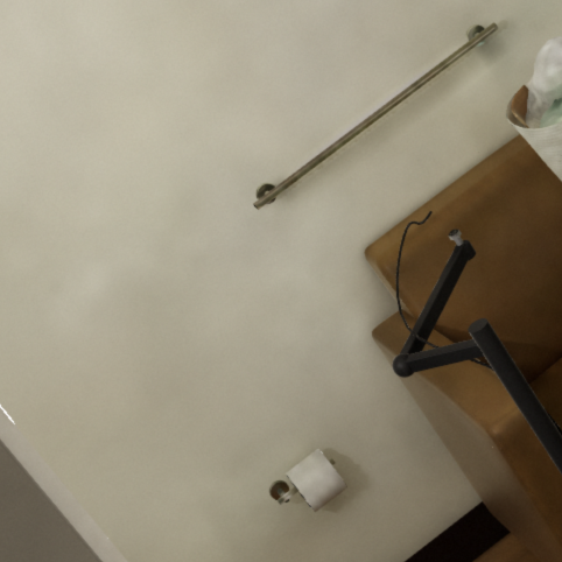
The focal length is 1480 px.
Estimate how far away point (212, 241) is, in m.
3.402
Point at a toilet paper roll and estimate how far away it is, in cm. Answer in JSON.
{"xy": [313, 476], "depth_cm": 350.8}
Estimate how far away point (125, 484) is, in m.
3.506
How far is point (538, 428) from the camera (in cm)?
233.3
